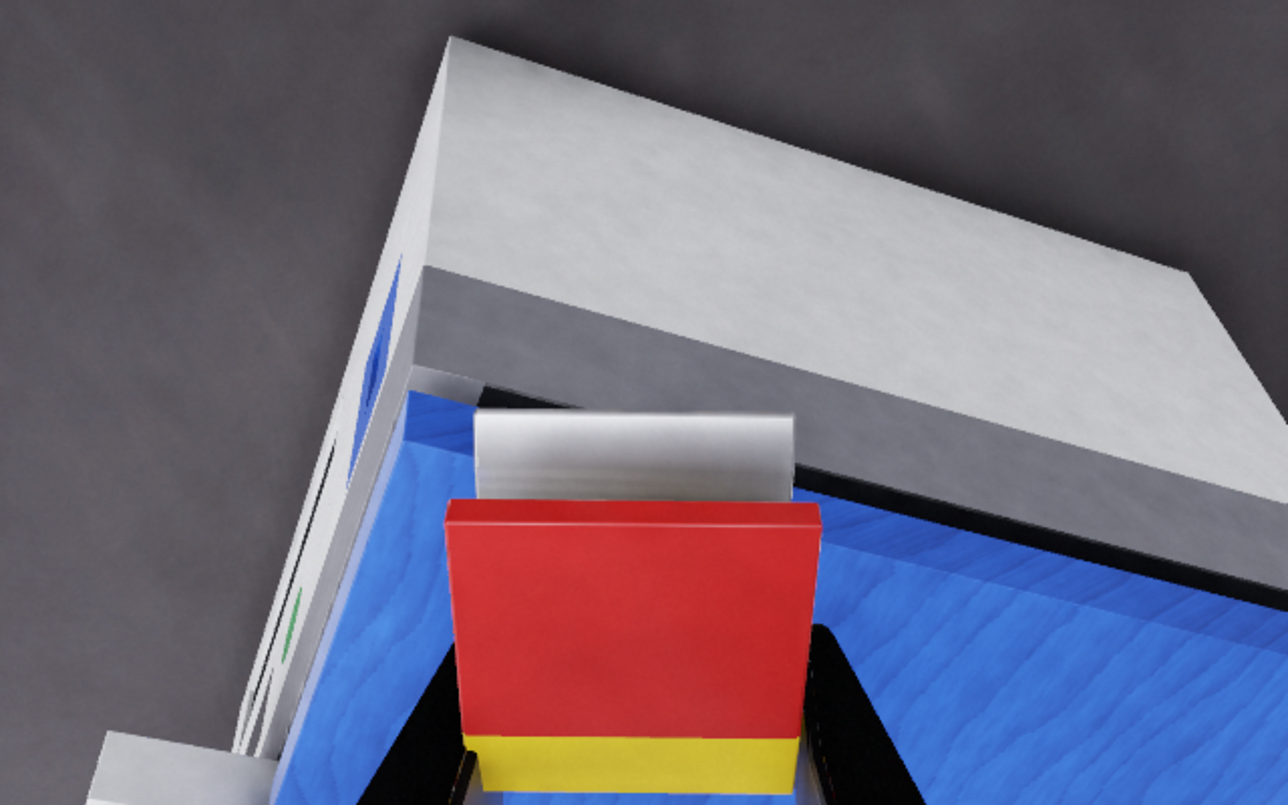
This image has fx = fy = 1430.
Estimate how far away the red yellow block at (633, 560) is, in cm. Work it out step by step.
Physical span ≈ 3.0 cm
Edge pixels: (631, 792), (635, 410)
Span in pixels = sqrt((635 - 631)^2 + (792 - 410)^2) = 382 px
Depth = focal length * physical span / span in pixels = 1430 * 3.0 / 382 = 11.2 cm
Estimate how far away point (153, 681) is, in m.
0.340
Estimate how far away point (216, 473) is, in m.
0.302
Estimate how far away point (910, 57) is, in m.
0.253
